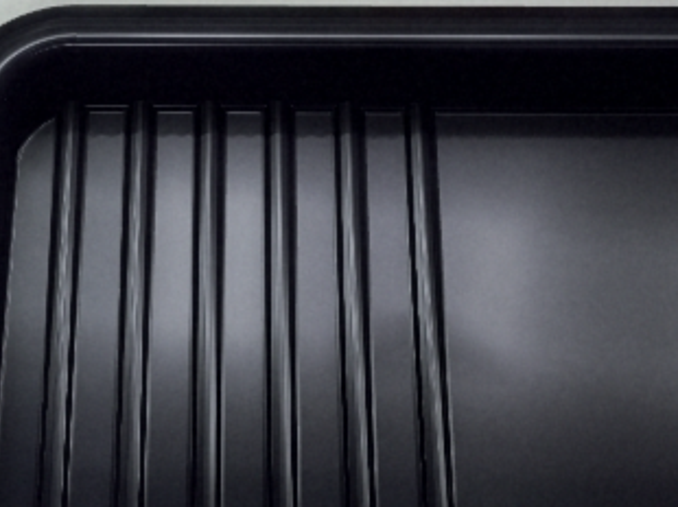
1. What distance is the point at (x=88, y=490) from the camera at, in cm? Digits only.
37
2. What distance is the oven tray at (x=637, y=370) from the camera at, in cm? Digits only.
39
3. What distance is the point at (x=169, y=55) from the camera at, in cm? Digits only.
39
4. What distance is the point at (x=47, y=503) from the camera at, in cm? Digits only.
37
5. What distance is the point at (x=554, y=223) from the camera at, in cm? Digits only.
41
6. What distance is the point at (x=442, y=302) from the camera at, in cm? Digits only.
40
